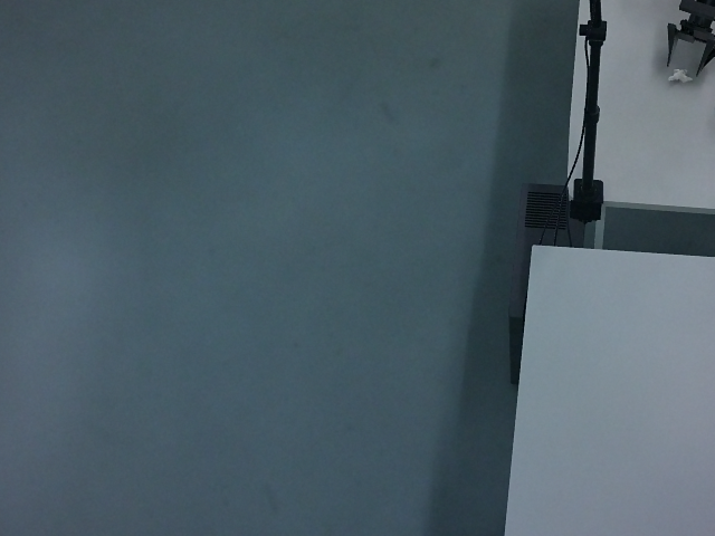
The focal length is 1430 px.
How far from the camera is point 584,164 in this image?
3.377m

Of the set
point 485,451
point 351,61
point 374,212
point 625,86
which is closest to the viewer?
point 625,86

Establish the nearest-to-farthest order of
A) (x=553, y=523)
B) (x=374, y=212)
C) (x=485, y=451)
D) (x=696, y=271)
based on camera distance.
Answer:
(x=553, y=523), (x=696, y=271), (x=485, y=451), (x=374, y=212)

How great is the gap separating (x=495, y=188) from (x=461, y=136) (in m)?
0.223

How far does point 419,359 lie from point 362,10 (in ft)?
4.377

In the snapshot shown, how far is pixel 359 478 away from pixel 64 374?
954mm

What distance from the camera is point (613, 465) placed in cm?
313.7

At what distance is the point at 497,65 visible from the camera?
4662 millimetres

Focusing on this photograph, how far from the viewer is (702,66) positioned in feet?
11.744

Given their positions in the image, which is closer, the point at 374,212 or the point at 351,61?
the point at 374,212

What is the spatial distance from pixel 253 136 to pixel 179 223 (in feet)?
1.270

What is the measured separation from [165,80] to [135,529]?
1.568m

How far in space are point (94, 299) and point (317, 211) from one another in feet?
2.417

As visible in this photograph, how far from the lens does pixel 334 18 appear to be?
4834 millimetres

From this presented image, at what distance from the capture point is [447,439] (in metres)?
4.019

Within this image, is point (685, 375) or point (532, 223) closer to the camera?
point (685, 375)

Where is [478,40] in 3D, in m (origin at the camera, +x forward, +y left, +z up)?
(4.721, -0.400, 0.750)

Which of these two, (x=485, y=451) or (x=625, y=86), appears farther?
(x=485, y=451)

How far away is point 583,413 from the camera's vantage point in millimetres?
3205

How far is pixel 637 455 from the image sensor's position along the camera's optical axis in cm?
314.3

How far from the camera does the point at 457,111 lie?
4587mm

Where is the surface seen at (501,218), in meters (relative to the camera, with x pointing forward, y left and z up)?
(4.367, -0.438, 0.152)

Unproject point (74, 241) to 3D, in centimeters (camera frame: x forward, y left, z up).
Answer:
(448.8, 88.8, 8.2)
